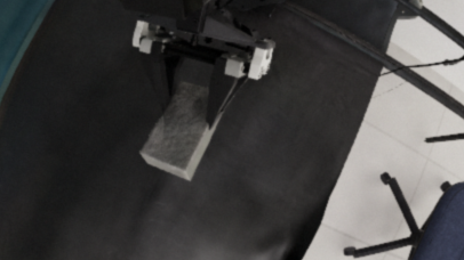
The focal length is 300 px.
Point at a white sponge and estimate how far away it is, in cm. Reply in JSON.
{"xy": [180, 129], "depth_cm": 32.0}
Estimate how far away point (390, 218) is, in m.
1.291
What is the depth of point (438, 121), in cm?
136.8
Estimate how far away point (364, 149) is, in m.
1.311
